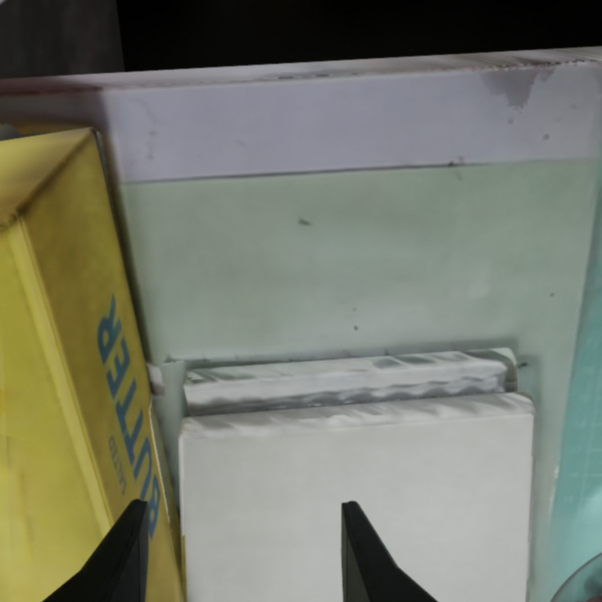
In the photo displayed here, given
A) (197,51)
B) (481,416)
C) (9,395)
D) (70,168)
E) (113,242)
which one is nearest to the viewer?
(9,395)

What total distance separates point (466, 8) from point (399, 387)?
77.1cm

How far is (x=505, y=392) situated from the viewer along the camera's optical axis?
0.979 feet

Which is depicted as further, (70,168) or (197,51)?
(197,51)

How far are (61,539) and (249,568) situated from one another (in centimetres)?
9.5

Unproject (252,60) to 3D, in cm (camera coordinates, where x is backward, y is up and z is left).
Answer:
(-98.9, 26.4, 5.3)

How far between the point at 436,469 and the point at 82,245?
0.137 metres

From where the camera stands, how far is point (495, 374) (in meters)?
0.297

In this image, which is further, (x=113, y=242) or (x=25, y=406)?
(x=113, y=242)

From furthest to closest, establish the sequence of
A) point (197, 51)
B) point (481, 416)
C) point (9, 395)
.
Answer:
point (197, 51)
point (481, 416)
point (9, 395)

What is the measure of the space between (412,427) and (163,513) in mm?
86

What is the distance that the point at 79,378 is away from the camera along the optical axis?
0.232 m

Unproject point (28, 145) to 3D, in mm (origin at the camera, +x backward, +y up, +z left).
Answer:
(-251, 44, 76)

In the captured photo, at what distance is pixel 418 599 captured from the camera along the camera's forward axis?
13.6cm

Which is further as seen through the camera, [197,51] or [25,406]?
[197,51]

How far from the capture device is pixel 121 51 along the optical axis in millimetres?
970

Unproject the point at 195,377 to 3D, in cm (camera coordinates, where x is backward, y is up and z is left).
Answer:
(-29.5, -2.5, 3.4)

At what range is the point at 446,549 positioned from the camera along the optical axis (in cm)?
31.6

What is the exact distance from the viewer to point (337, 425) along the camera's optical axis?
290 millimetres

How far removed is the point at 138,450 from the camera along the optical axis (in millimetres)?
274

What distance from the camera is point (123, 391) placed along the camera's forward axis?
0.265 metres

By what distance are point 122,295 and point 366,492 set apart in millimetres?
104

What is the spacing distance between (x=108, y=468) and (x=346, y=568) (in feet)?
0.345
